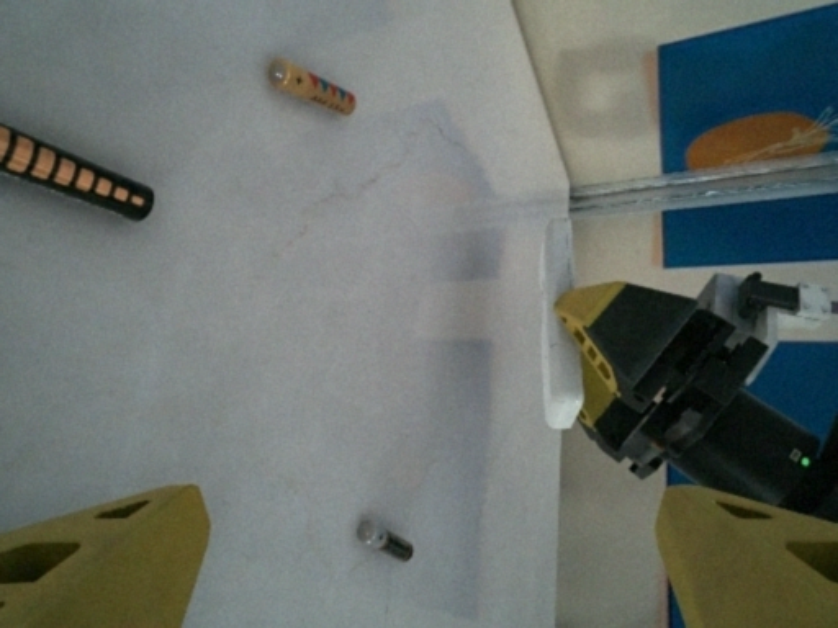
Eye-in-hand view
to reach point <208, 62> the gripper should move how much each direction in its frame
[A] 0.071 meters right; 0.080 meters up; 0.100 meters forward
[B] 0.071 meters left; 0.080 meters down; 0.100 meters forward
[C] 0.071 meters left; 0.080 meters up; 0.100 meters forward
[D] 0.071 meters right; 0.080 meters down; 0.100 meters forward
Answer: C
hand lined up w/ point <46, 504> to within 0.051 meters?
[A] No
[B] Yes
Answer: A
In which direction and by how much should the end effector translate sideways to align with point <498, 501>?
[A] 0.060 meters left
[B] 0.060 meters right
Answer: B
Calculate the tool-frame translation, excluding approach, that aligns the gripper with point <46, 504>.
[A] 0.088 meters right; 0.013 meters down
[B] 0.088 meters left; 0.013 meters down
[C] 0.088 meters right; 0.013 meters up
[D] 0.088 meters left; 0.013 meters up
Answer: B
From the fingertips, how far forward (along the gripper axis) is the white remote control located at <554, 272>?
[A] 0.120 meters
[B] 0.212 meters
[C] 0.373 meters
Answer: B
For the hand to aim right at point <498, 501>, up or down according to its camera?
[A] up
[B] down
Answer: B
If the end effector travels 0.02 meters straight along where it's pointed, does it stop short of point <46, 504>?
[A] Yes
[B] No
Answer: B
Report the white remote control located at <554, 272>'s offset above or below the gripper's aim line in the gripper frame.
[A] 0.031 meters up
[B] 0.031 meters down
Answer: B
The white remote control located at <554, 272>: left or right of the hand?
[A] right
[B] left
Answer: A
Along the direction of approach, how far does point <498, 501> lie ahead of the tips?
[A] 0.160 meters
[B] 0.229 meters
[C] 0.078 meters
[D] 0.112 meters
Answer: B
